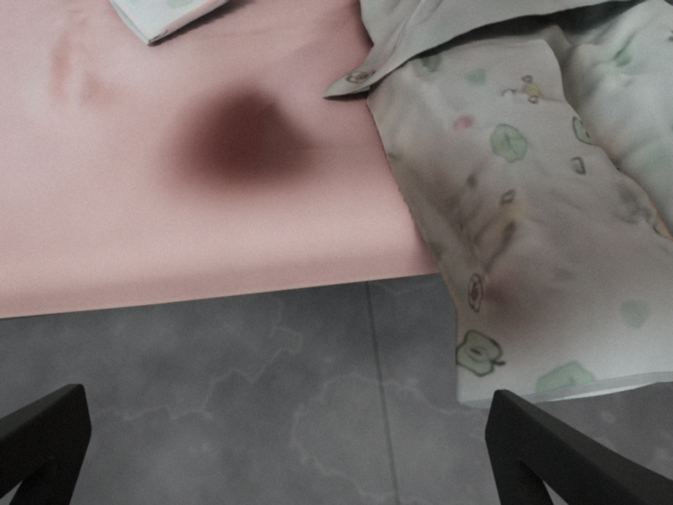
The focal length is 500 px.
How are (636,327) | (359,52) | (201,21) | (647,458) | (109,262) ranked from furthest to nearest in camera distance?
(647,458) > (201,21) > (359,52) > (109,262) > (636,327)

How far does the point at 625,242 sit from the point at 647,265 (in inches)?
0.43

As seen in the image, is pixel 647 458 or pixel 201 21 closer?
pixel 201 21

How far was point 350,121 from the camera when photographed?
0.27 meters

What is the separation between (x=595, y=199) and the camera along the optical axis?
0.20 m

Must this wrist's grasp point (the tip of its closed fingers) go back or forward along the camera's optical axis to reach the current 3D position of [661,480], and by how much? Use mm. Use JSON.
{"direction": "back", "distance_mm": 40}

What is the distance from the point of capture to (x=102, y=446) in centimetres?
91.8

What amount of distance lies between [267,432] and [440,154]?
2.610 ft

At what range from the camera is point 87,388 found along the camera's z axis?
0.97 metres

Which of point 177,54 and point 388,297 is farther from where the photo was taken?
point 388,297

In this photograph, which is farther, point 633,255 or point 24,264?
point 24,264

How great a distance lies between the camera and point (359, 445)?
2.921 feet

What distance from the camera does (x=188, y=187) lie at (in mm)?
258

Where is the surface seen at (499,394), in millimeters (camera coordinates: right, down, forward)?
(36, 31, 109)

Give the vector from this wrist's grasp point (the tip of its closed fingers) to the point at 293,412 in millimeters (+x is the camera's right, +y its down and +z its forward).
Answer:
(-70, 262, 813)

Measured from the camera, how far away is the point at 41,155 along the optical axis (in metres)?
0.27

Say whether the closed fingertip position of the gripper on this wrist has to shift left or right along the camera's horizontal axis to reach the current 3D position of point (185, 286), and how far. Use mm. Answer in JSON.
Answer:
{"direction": "left", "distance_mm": 68}

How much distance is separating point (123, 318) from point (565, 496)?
1073mm

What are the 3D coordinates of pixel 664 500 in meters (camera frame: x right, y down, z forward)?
(0.044, 0.033, 0.067)

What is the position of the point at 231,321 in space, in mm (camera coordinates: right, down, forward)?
(-214, 140, 1019)

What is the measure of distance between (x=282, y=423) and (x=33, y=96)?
0.75 m

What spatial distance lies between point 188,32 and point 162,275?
6.54 inches

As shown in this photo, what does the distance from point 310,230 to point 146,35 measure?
0.17 meters

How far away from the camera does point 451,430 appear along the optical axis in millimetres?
892

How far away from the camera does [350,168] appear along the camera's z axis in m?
0.26

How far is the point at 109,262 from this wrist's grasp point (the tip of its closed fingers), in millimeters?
168

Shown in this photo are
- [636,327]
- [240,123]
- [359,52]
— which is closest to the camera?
[636,327]
